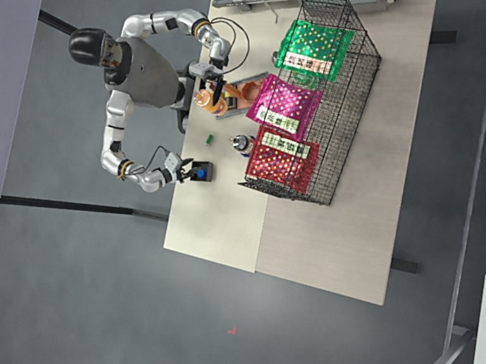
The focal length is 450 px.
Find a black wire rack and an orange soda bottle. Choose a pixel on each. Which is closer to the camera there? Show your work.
Black wire rack: at (276, 193), depth: about 118.5 cm
Orange soda bottle: at (202, 102), depth: about 139.9 cm
Depths: 118.5 < 139.9
Closer: black wire rack
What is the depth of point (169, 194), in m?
2.73
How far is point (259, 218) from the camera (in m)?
1.53
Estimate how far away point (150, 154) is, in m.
2.84
